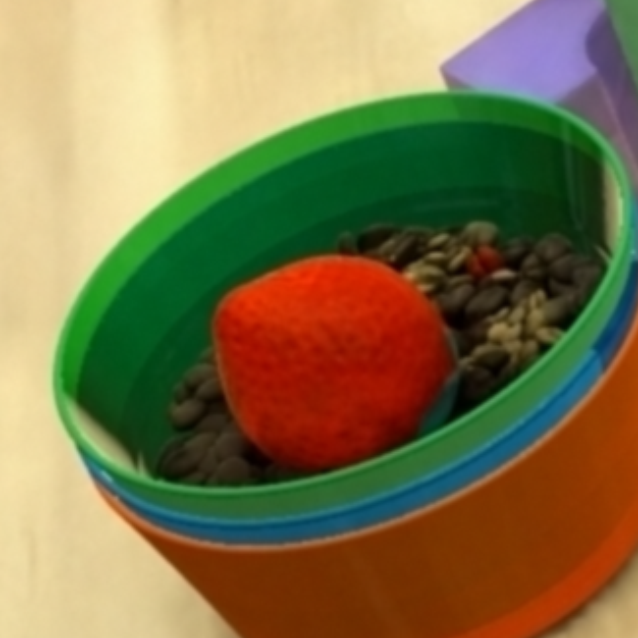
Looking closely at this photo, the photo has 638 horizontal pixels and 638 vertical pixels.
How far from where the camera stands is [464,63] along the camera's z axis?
0.864 m

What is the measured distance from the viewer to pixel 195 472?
789 millimetres

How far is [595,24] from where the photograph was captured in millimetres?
859

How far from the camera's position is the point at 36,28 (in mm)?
1020

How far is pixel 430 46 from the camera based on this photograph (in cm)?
94.7

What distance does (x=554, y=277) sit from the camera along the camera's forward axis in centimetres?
79.7

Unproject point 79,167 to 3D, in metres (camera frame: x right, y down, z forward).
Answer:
(-0.058, -0.036, 0.961)

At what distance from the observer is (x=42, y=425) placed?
885mm

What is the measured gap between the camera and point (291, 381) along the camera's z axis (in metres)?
0.760

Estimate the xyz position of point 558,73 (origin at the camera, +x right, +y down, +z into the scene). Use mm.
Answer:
(51, -52, 847)
